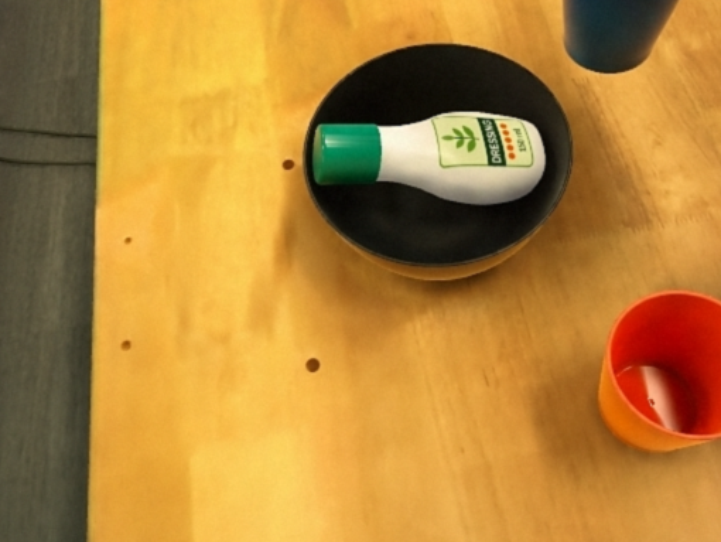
- is the white bottle @ column 494, row 169 thinner than 10 cm across
= yes
- How far away does the white bottle @ column 494, row 169 sit from the point where this was shot, in cm? Just the number.
= 46.0
- What's your best estimate of how long the white bottle @ column 494, row 169 is, in cm? Just the number.
= 10.7
- Could you tell me how far apart the dark blue cup @ column 614, row 33 and the orange cup @ column 690, row 354 really are, in cm? Just the number.
= 19.2
